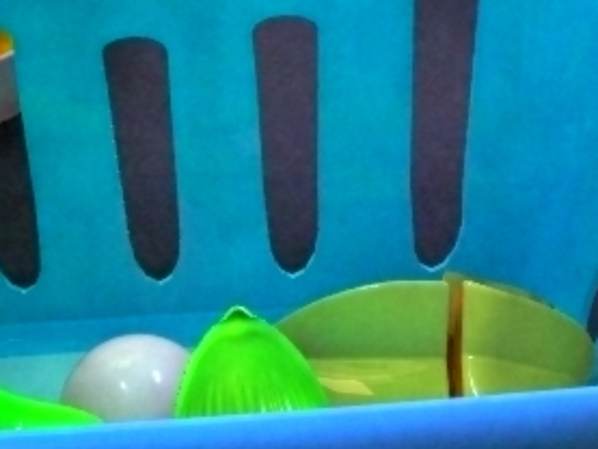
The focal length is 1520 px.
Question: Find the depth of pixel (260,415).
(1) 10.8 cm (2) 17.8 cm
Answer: 2

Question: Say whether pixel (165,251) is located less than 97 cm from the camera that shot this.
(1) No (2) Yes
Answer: 2

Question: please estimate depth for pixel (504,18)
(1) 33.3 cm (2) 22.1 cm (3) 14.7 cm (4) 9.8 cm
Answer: 1

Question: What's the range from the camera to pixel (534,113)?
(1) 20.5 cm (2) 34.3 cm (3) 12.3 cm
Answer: 2

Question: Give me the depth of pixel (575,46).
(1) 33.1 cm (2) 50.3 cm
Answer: 1

